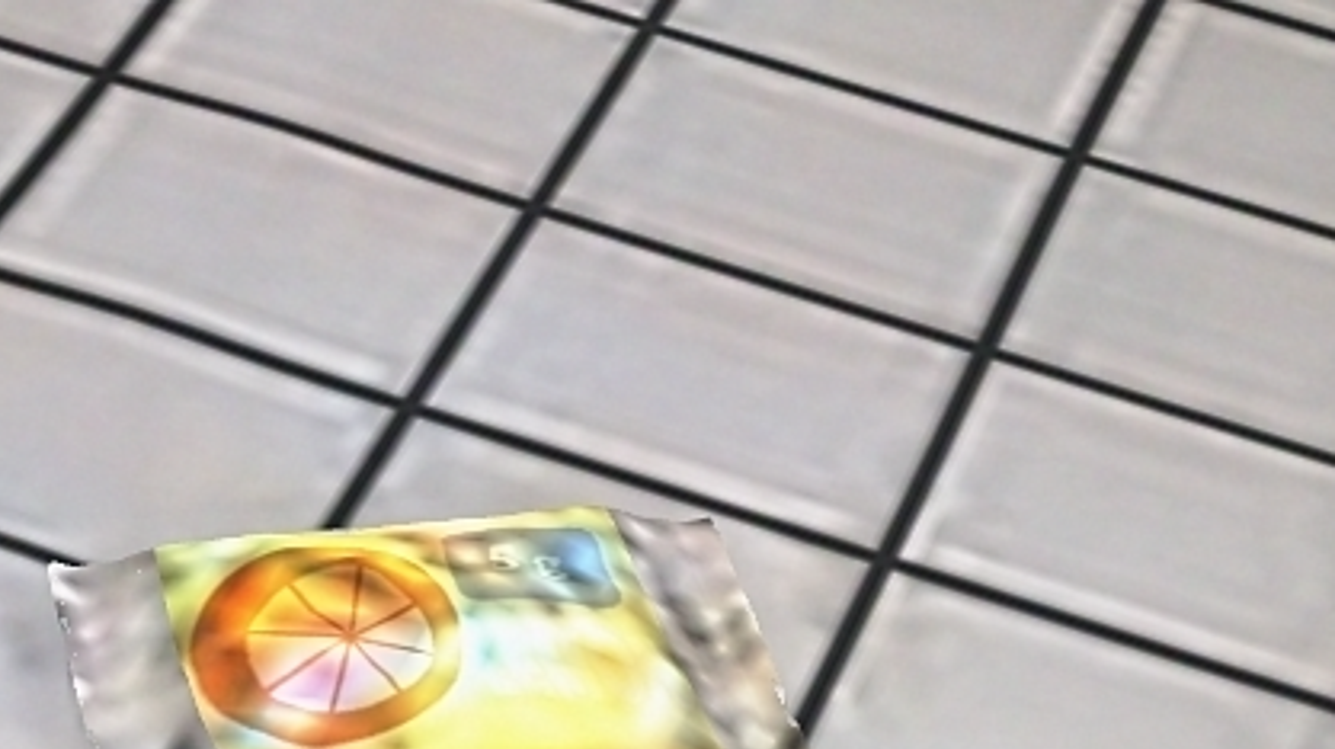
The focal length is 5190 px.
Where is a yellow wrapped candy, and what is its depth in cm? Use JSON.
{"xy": [369, 692], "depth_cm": 45.1}
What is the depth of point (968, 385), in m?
0.51
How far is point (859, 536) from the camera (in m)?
0.49
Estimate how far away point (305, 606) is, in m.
0.46
